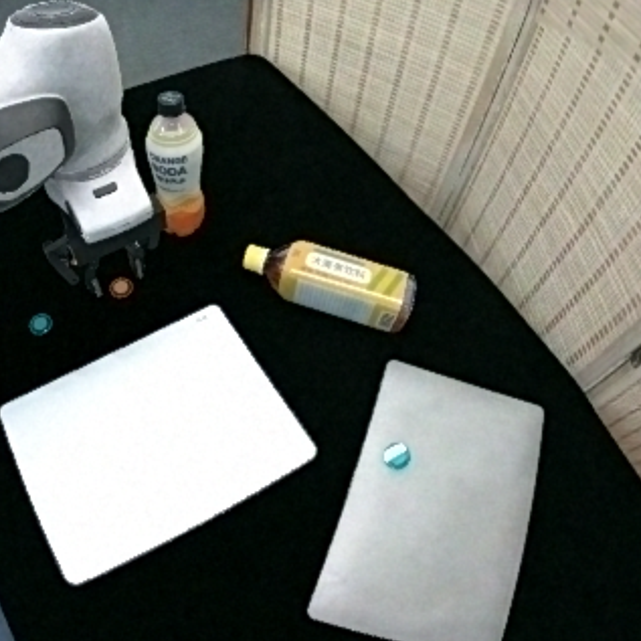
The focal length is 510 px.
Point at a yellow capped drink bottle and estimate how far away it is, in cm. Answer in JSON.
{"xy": [383, 302], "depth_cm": 56.4}
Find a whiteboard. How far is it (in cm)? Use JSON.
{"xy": [104, 480], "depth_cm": 48.1}
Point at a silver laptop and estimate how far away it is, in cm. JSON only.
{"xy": [451, 565], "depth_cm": 43.4}
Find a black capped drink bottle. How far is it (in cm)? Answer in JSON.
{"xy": [185, 154], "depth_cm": 55.4}
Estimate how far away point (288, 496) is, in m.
0.488
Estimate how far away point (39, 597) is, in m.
0.404
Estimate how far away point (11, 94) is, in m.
0.305
